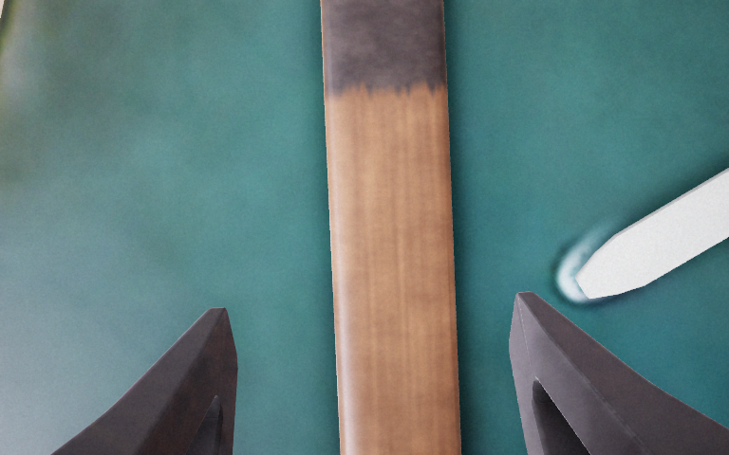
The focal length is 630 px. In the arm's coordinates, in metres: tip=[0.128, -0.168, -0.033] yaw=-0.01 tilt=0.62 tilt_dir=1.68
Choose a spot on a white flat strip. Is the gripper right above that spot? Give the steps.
White flat strip: pixel (650, 242)
Where the gripper would land: (379, 307)
Error right in the picture ≈ 0.059 m
Error up in the picture ≈ 0.011 m
Picture right, in the arm's axes = (cos(yaw), sin(yaw)) = (cos(-0.01), sin(-0.01)) = (1.000, -0.010)
Picture up, in the arm's axes = (-sin(yaw), cos(yaw)) = (0.010, 1.000)
Move = error right × picture right + error up × picture up = 0.059 × (1.000, -0.010) + 0.011 × (0.010, 1.000) = (0.059, 0.010) m
Goal = tip + move = (0.128, -0.168) + (0.059, 0.010) = (0.187, -0.158) m
Length of the move = √(0.059² + 0.010²) = 0.060 m
Lined up (within 0.02 m)? 0.060 ≥ 0.02, so no
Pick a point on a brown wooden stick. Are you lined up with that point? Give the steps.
Brown wooden stick: pixel (379, 223)
Where the gripper would land: (379, 307)
Error right in the picture ≈ 0.001 m
Error up in the picture ≈ 0.018 m
Picture right, in the arm's axes = (cos(yaw), sin(yaw)) = (cos(-0.01), sin(-0.01)) = (1.000, -0.010)
Picture up, in the arm's axes = (-sin(yaw), cos(yaw)) = (0.010, 1.000)
Move = error right × picture right + error up × picture up = 0.001 × (1.000, -0.010) + 0.018 × (0.010, 1.000) = (0.001, 0.018) m
Goal = tip + move = (0.128, -0.168) + (0.001, 0.018) = (0.129, -0.150) m
Length of the move = √(0.001² + 0.018²) = 0.018 m
Lined up (within 0.02 m)? 0.018 < 0.02, so yes
